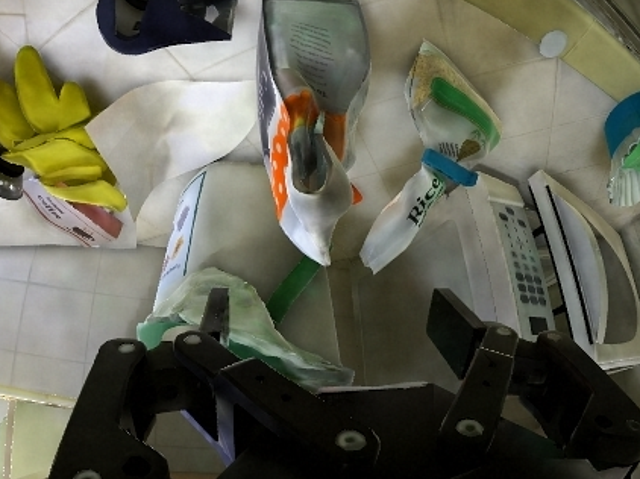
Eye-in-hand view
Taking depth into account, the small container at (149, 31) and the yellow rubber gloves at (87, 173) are 22.5 cm apart.
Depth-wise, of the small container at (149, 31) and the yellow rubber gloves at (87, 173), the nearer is the small container.
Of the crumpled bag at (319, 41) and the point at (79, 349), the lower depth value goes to the crumpled bag at (319, 41).
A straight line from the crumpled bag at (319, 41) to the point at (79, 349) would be 51.0 cm long.
